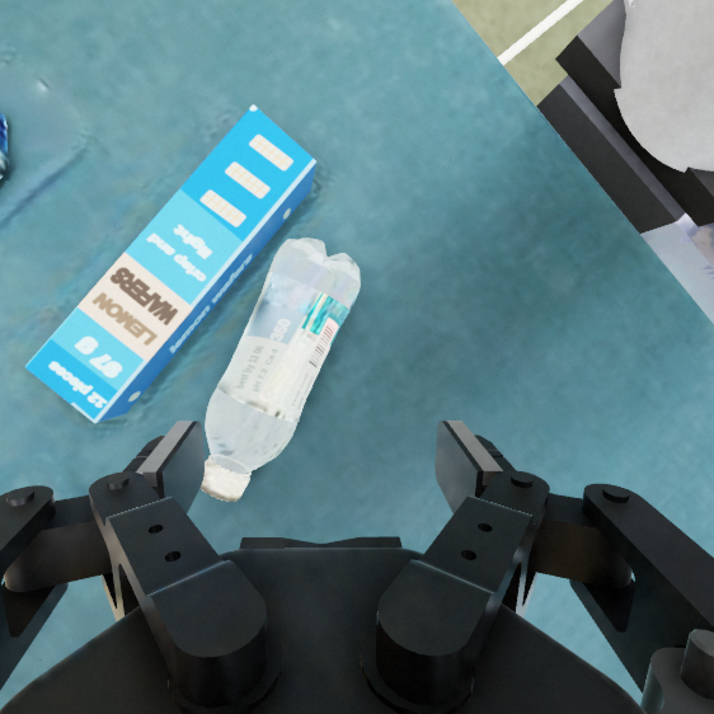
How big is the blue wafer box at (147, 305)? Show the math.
Actual size: about 20.7 cm
Endpoints: (66, 400), (292, 139)
Size in the image = sqrt((292 - 66)^2 + (400 - 139)^2) = 345 px
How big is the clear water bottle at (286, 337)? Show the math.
Actual size: about 14.3 cm
Endpoints: (226, 468), (326, 253)
Size in the image = sqrt((326 - 226)^2 + (468 - 253)^2) = 237 px
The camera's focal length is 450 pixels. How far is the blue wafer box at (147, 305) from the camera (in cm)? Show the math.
Depth = focal length * actual size / size in the image = 450 * 20.7 / 345 = 27.0 cm
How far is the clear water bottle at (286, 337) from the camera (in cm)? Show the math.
Depth = focal length * actual size / size in the image = 450 * 14.3 / 237 = 27.2 cm
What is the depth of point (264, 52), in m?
0.32
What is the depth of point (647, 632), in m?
0.08
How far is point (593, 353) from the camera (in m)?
0.34
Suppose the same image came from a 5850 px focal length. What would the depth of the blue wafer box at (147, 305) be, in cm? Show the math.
Depth = focal length * actual size / size in the image = 5850 * 20.7 / 345 = 351.0 cm
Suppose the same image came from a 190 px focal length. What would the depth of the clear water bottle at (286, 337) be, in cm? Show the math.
Depth = focal length * actual size / size in the image = 190 * 14.3 / 237 = 11.5 cm
